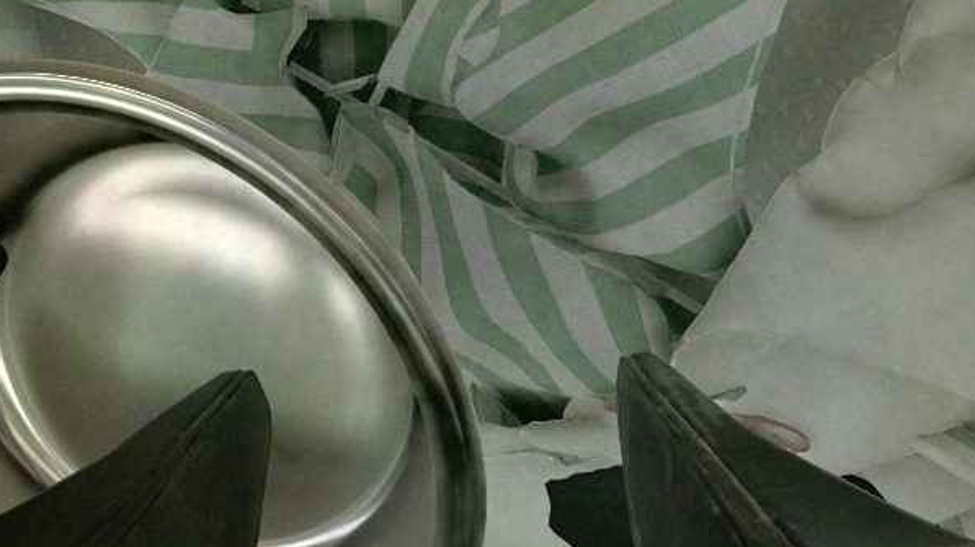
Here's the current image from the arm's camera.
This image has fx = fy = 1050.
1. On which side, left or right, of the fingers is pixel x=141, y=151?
left
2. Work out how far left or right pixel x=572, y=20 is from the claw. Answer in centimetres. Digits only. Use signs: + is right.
3.0
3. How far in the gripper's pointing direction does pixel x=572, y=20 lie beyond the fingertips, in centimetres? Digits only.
10.1
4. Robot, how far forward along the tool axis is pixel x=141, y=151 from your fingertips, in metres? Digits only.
0.049
